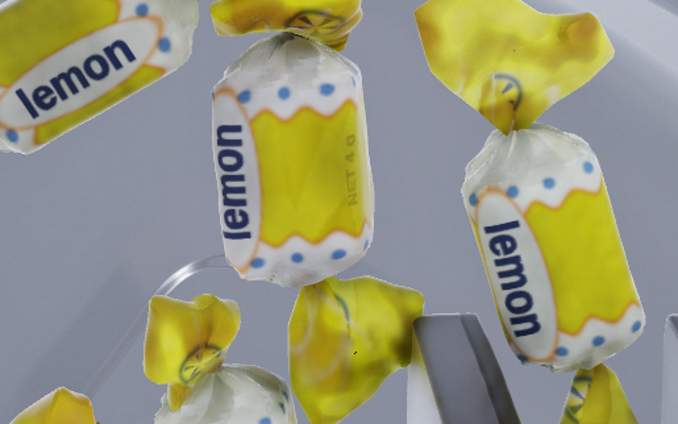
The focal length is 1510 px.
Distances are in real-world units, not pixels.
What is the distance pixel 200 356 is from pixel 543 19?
0.049 metres

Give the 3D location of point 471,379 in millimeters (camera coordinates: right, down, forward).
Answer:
(13, 16, 150)

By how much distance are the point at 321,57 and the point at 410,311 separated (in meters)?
0.031

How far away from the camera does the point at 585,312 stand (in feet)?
0.511

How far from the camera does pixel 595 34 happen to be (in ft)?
0.498

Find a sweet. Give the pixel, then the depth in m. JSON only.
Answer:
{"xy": [583, 306], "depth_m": 0.156}

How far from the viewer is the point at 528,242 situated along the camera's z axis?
154 millimetres

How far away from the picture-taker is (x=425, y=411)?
0.507 ft

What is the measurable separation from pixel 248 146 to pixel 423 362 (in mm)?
29

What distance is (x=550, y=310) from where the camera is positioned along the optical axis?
156 mm

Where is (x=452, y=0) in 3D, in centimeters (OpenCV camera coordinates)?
(1.1, -2.1, 15.1)

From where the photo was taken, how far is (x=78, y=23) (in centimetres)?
14.4

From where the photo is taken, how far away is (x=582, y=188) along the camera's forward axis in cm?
15.2

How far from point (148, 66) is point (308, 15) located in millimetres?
16

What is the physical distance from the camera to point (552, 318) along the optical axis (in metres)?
0.156
